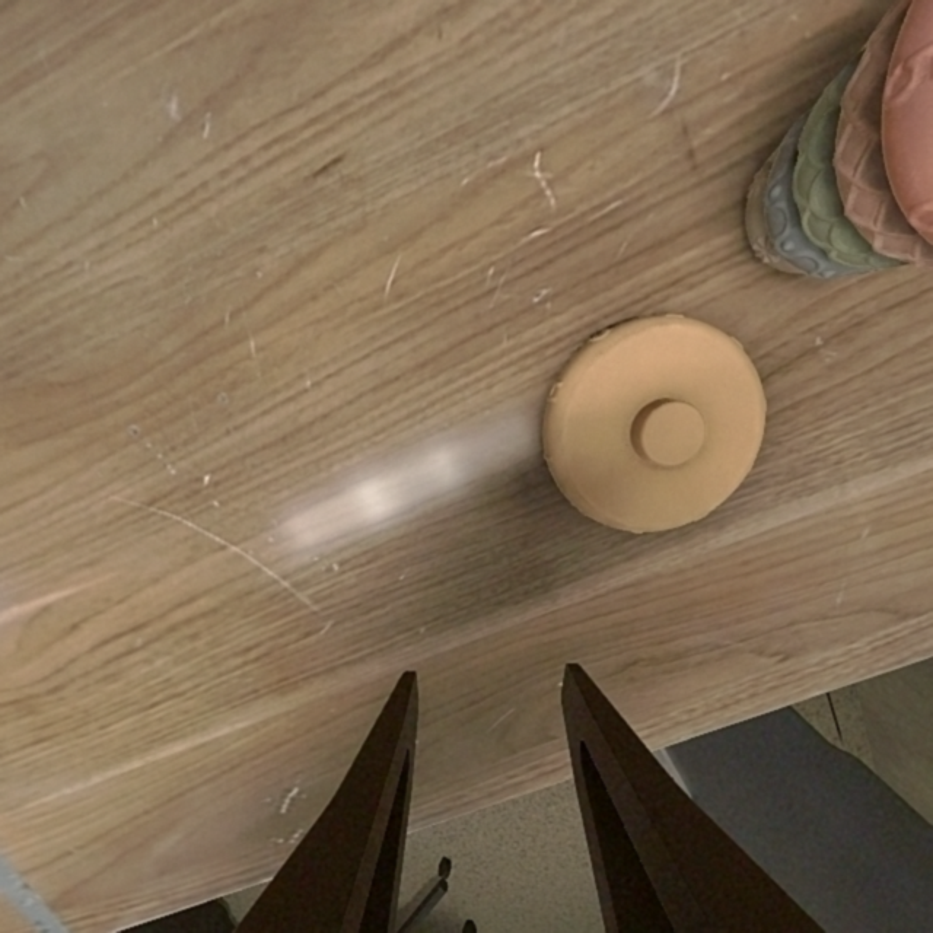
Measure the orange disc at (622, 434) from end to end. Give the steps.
Real size ≈ 9.1 cm
Edge pixels: (546, 462), (761, 384)
Apparent size = sqrt((761 - 546)^2 + (462 - 384)^2) = 229 px
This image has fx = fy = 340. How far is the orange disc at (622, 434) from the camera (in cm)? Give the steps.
Distance from the camera = focal length * real size / apparent size = 340 * 9.1 / 229 = 13.5 cm
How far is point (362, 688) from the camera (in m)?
0.187
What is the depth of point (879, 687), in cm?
112.1
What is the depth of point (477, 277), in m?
0.146
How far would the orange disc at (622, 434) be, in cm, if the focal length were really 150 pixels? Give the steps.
Distance from the camera = focal length * real size / apparent size = 150 * 9.1 / 229 = 6.0 cm
